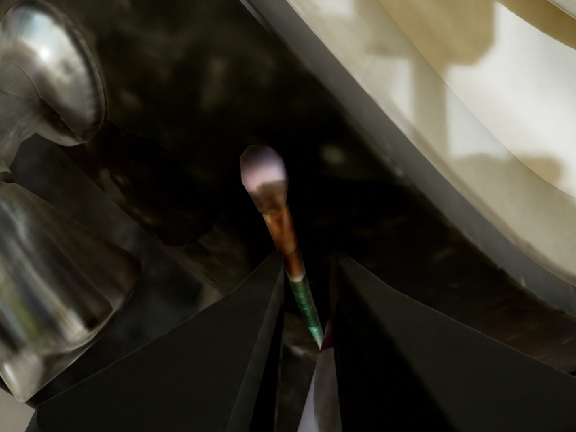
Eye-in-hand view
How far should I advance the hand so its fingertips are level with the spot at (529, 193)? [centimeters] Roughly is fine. 3
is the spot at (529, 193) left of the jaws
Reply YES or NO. NO.
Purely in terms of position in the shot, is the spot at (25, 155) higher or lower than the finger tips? Higher.
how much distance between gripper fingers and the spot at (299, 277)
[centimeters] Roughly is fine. 1
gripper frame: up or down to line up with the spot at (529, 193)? up
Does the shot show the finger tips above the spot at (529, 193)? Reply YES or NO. NO.
